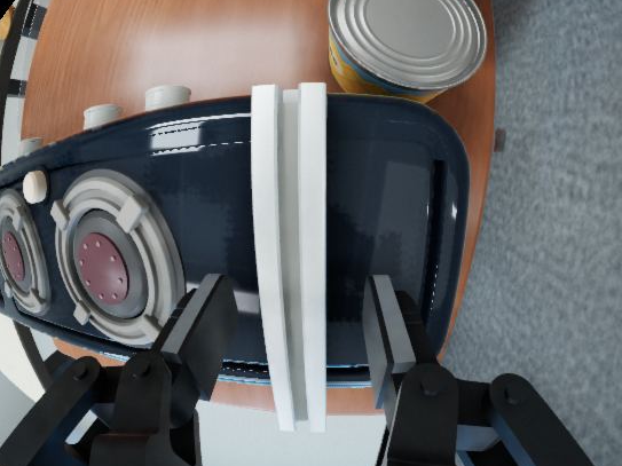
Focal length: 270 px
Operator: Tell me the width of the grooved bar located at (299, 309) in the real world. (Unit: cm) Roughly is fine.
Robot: 2
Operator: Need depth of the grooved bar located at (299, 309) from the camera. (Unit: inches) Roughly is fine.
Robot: 3
